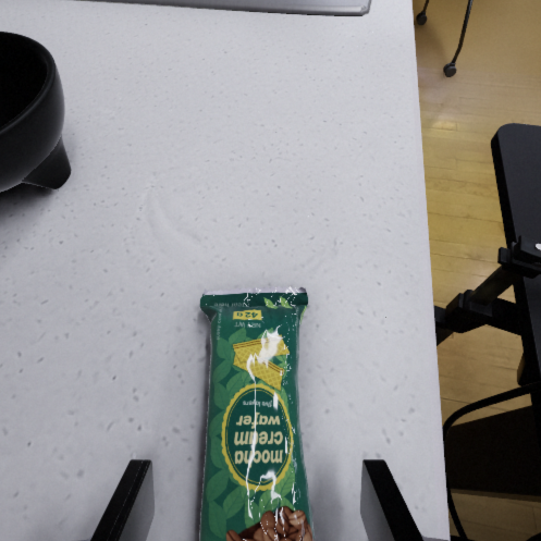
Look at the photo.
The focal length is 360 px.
From the camera, the point at 173,306 is more distant than the point at 267,540 by 0.068 meters.
From the camera, the point at 328,94 is more distant than the point at 259,412 by 0.136 meters.
From the camera, the point at 434,120 is more distant than the point at 155,10 by 1.205 meters.
The camera depth at the point at 495,198 is 1.341 meters.
The actual distance between the point at 173,306 and the point at 328,94 is close to 0.208 meters.
